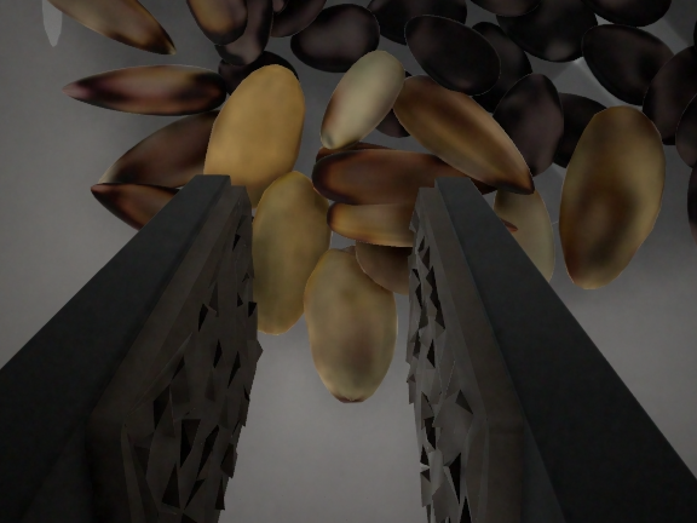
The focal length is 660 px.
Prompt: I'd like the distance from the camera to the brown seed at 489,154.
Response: 3.4 inches

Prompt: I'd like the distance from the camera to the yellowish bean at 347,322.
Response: 3.6 inches

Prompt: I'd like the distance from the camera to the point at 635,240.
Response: 3.4 inches

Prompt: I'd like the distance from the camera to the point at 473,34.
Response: 3.7 inches

